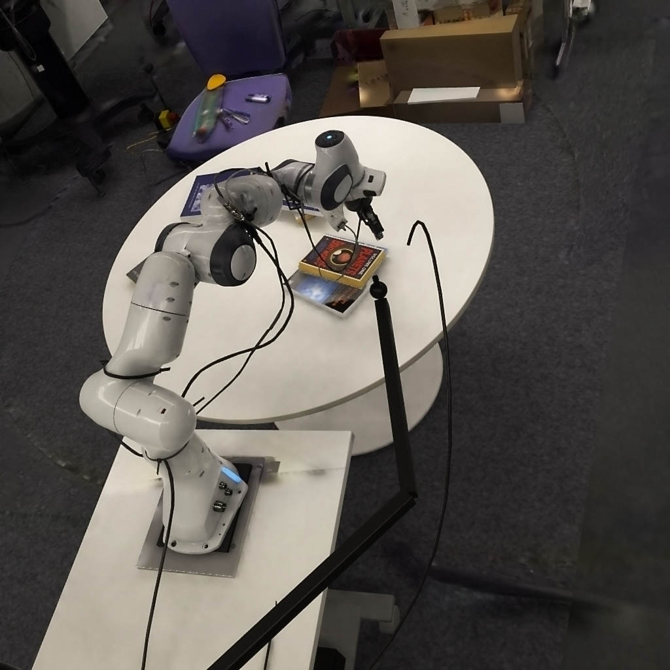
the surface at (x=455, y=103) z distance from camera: 10.9 ft
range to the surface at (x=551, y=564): 6.7 ft
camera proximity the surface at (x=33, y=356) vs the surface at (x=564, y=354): the surface at (x=564, y=354)
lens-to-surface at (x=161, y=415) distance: 4.0 ft
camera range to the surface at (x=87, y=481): 8.7 ft
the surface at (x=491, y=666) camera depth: 6.3 ft
